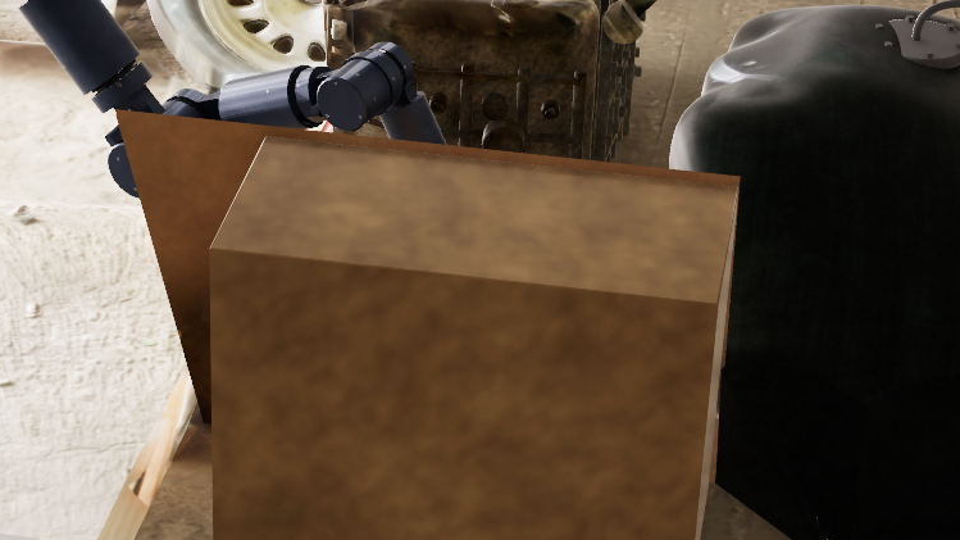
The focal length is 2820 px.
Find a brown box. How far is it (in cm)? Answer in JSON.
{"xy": [510, 398], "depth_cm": 277.0}
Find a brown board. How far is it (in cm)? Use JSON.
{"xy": [205, 185], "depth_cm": 298.0}
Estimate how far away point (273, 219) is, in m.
2.781
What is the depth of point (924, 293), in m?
3.005
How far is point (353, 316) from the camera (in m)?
2.745
